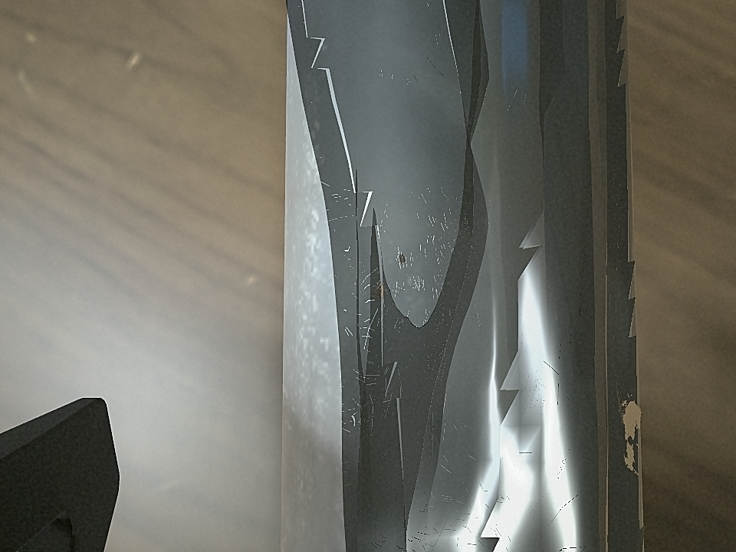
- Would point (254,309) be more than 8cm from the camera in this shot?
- Yes.
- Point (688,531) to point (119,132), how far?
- About 14.3cm.
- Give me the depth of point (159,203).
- About 15.2cm.
